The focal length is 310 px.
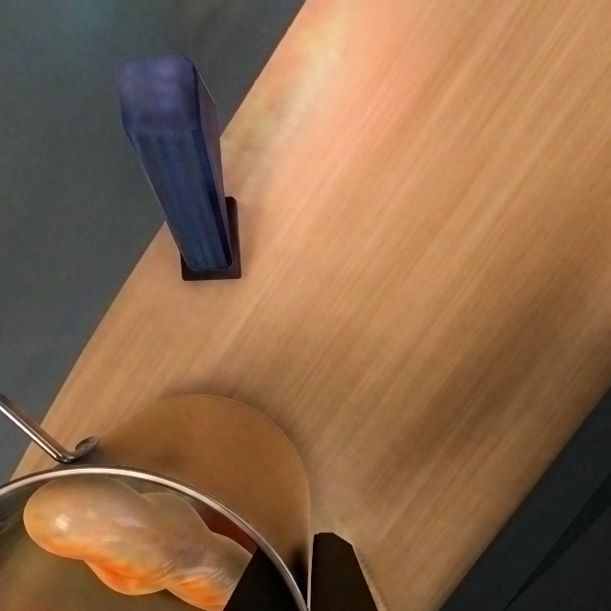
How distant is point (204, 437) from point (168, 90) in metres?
0.100

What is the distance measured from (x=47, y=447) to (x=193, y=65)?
0.354ft

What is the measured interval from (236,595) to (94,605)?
0.084 m

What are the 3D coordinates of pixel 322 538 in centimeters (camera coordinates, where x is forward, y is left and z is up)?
(9.6, -0.5, -7.2)

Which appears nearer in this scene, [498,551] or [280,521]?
[280,521]

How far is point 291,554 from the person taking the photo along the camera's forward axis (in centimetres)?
8.0

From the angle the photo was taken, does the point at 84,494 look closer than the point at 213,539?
Yes

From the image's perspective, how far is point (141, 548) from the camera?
0.078 m

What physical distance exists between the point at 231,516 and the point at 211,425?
38 millimetres

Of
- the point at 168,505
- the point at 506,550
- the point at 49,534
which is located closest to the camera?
the point at 49,534

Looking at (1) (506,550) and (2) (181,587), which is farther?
(1) (506,550)

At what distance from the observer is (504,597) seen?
115 millimetres

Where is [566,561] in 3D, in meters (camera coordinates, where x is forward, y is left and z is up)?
(0.104, -0.091, -0.089)

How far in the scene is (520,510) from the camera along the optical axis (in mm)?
130

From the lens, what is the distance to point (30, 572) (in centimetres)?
10.4

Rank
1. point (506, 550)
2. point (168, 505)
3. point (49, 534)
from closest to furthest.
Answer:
point (49, 534) → point (168, 505) → point (506, 550)

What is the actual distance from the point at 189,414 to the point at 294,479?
0.043 m

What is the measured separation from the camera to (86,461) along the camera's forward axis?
0.079 m

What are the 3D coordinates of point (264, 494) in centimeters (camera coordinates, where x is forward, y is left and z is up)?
(8.6, 1.1, -5.3)

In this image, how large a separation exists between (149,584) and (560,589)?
0.426 ft

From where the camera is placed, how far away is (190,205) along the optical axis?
0.348 feet

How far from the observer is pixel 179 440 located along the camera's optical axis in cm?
8.9

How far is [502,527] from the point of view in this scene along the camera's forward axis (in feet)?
0.440
